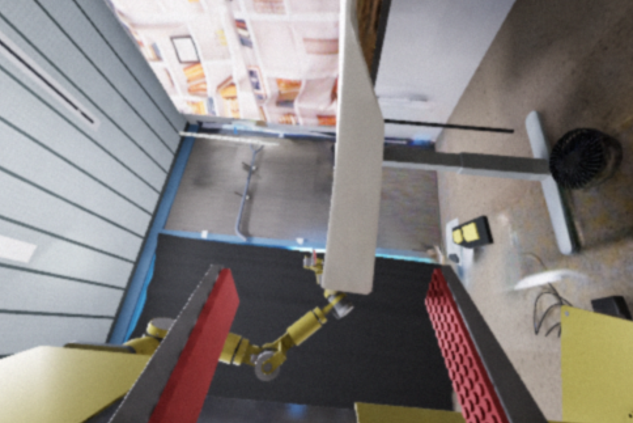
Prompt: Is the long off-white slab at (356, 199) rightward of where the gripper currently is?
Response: Yes

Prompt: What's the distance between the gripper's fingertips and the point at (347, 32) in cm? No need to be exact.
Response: 11

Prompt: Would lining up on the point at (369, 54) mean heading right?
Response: Yes

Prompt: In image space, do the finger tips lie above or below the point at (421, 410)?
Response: Above

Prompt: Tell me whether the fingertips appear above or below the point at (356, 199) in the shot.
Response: Below

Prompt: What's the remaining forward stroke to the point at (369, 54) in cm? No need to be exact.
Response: 26

